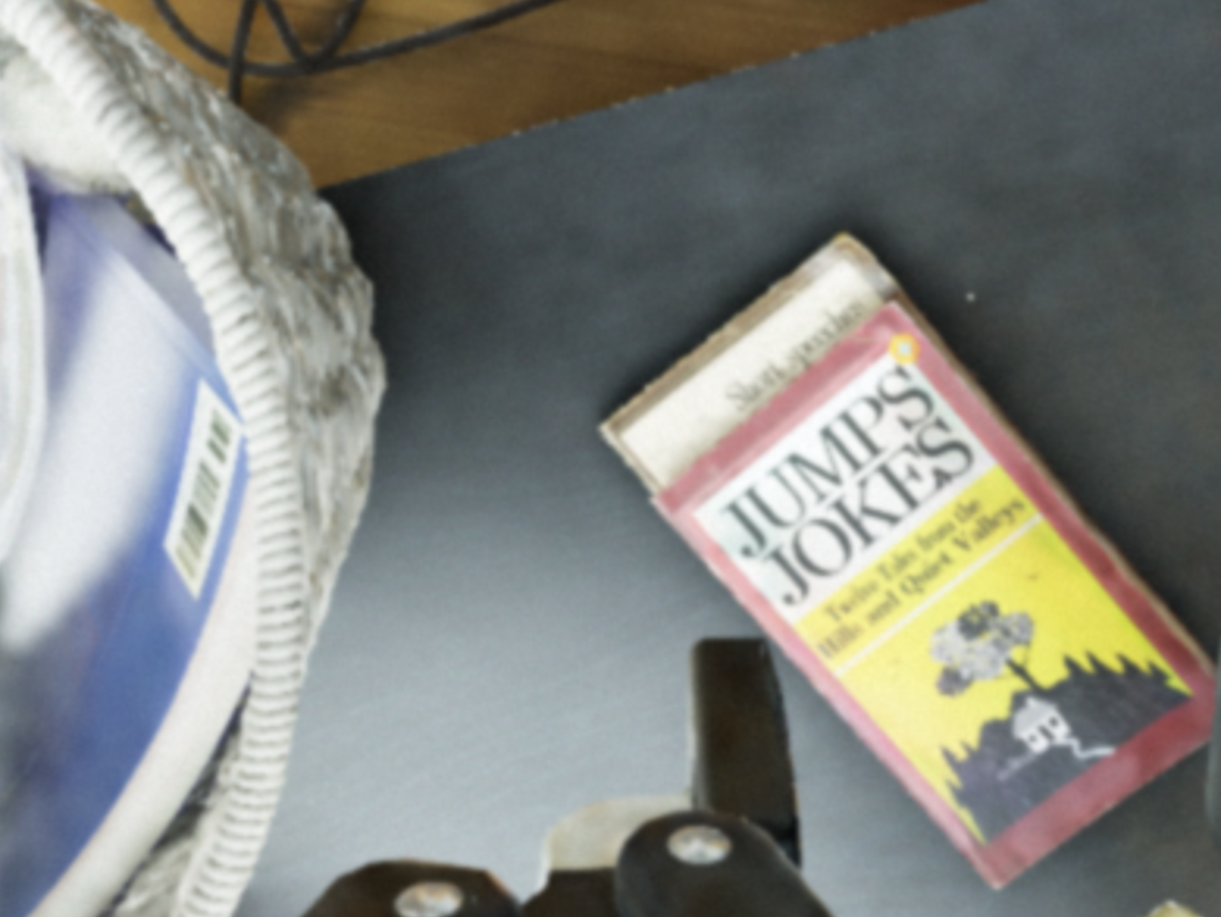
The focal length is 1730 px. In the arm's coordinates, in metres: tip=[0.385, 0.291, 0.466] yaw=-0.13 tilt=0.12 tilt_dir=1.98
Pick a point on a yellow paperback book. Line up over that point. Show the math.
Yellow paperback book: pixel (900, 564)
Spot straight below the gripper: (830, 304)
Error right in the image ≈ 0.023 m
Error up in the image ≈ -0.084 m
Image right, in the arm's axes = (cos(yaw), sin(yaw)) = (cos(-0.13), sin(-0.13)) = (0.992, -0.130)
Image up, in the arm's axes = (-sin(yaw), cos(yaw)) = (0.130, 0.992)
Move = error right · image right + error up · image up = 0.023 · (0.992, -0.130) + (-0.084) · (0.130, 0.992) = (0.012, -0.086) m
Goal = tip + move = (0.385, 0.291) + (0.012, -0.086) = (0.397, 0.205) m
Distance to move = √(0.012² + (-0.086)²) = 0.087 m
Already lined up (within 0.02 m)? 0.087 ≥ 0.02, so no
